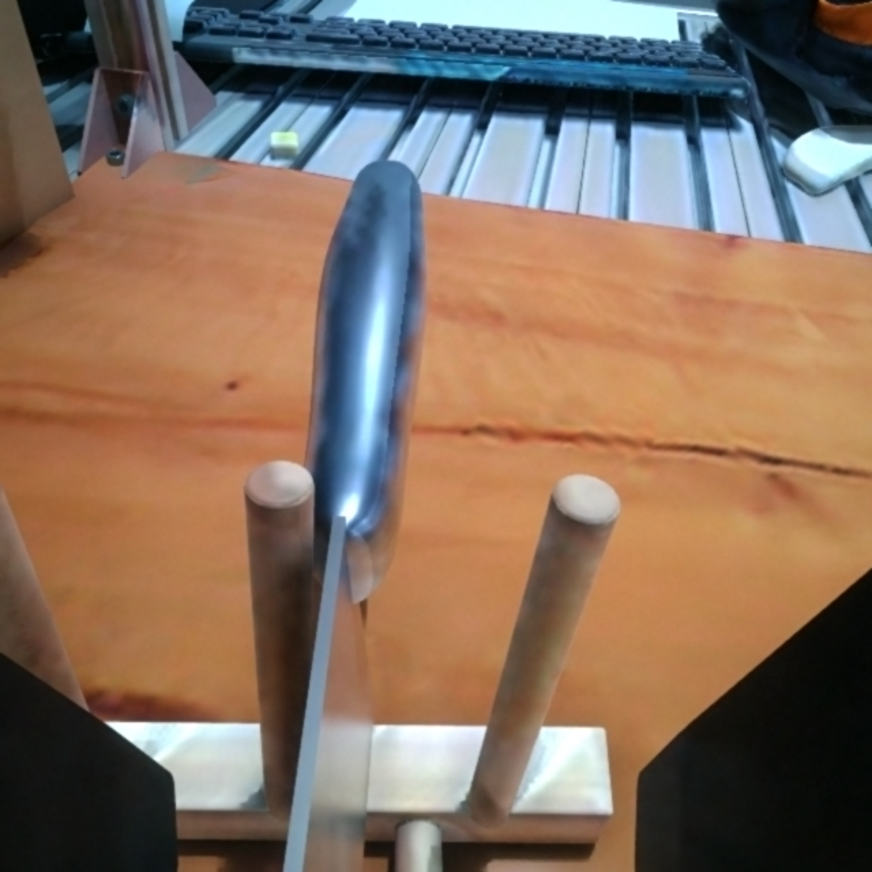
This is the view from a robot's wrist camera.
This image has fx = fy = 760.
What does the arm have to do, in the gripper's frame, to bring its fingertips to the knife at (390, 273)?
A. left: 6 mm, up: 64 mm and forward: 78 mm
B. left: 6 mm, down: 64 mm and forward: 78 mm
A
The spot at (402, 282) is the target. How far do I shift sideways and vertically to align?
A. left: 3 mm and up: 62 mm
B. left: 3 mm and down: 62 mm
A
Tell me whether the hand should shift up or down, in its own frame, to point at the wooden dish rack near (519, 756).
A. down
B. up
A
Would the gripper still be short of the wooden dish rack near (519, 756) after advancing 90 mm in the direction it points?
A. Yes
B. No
B
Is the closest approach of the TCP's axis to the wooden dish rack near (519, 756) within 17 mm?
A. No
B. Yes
A
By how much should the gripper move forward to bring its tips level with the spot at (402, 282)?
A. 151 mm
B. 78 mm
B
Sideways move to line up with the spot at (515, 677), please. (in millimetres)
Right: 16 mm.
